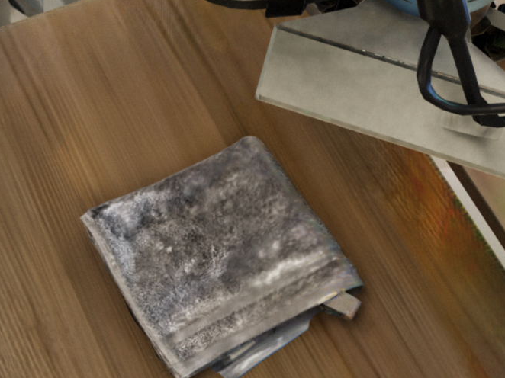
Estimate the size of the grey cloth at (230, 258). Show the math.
True span ≈ 17.6 cm
Edge pixels: (129, 312), (316, 214)
Span in the image = sqrt((316 - 129)^2 + (312 - 214)^2) = 211 px
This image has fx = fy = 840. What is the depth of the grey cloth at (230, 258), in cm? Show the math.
Depth = focal length * true span / span in the image = 840 * 17.6 / 211 = 70.1 cm
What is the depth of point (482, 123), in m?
0.31
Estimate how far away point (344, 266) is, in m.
0.69
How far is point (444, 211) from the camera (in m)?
0.75
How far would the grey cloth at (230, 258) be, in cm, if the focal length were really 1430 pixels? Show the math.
Depth = focal length * true span / span in the image = 1430 * 17.6 / 211 = 119.3 cm
